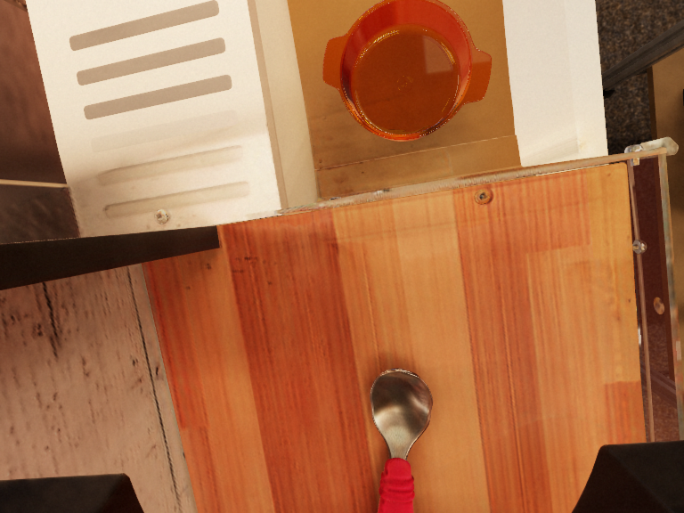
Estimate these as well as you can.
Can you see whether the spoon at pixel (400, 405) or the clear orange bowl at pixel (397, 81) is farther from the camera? the clear orange bowl
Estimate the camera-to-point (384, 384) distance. 0.203 meters
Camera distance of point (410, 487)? 0.202 meters
